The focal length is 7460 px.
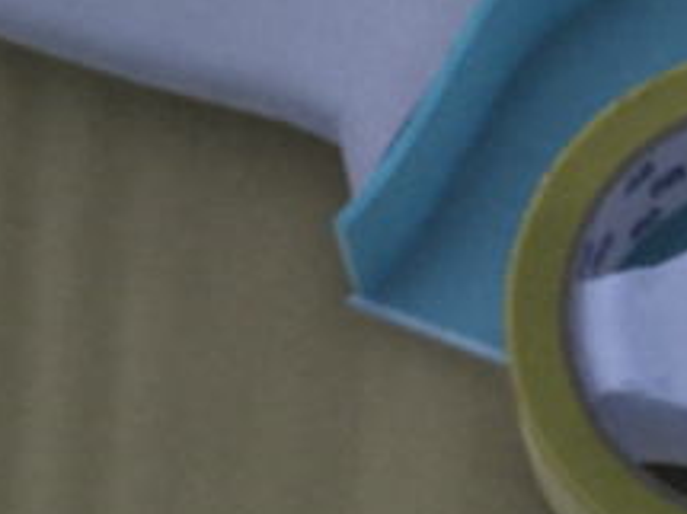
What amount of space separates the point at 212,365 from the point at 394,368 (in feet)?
0.111

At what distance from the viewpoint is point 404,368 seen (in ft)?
4.515

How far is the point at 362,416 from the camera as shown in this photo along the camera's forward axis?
1.374 m

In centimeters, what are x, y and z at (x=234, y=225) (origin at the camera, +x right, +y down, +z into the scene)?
(-2.0, -0.6, 138.6)

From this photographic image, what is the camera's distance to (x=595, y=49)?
1.386m

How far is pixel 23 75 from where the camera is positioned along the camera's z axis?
1397 mm

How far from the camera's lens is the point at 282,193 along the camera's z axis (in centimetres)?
138.7

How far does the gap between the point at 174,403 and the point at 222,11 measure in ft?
0.252

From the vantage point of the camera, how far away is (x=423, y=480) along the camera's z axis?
1370mm

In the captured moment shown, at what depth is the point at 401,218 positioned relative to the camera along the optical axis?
136.0cm

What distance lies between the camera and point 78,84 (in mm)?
1395

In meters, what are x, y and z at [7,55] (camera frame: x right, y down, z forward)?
(-0.063, -0.038, 1.398)

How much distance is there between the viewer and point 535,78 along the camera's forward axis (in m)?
1.386

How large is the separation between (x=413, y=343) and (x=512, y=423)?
0.024 meters

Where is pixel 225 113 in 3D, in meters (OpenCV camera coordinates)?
(-0.022, -0.027, 1.392)

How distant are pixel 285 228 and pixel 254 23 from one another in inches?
1.99
